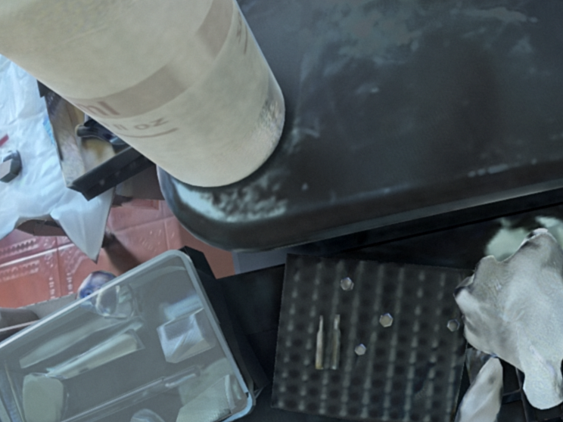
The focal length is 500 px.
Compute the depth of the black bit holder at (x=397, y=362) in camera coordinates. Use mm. ~245 mm.
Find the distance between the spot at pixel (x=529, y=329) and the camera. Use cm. ~20.9 cm.
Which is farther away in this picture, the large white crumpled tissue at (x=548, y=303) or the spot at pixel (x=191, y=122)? The large white crumpled tissue at (x=548, y=303).
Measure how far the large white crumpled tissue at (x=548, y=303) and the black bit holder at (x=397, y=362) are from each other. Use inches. ~3.3 in.
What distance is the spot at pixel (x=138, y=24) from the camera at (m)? ~0.118 m.
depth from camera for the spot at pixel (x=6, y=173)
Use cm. ~71.6 cm.
